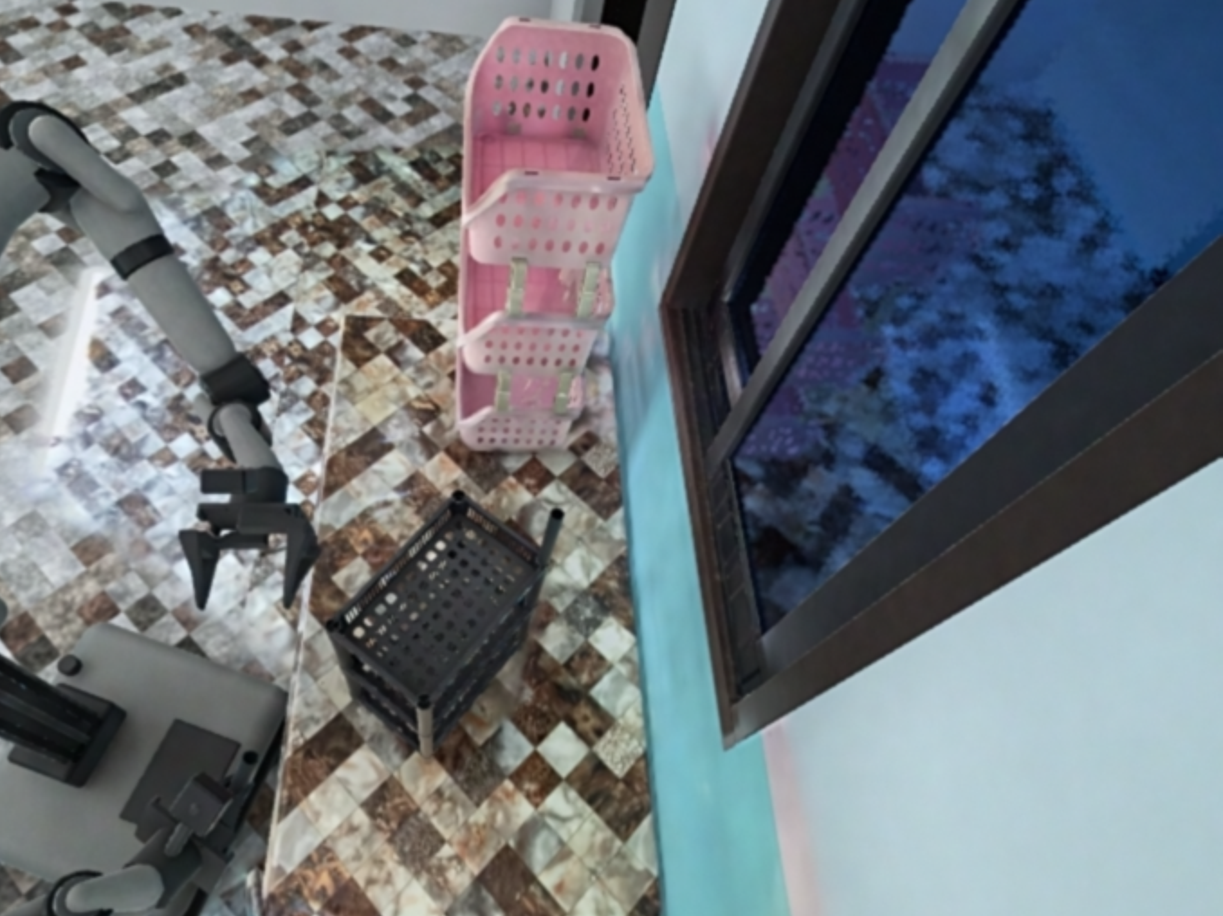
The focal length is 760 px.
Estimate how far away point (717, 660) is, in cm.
96.2
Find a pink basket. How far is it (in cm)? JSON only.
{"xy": [547, 211], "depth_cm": 99.0}
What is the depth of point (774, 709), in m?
0.79
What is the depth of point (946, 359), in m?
0.58
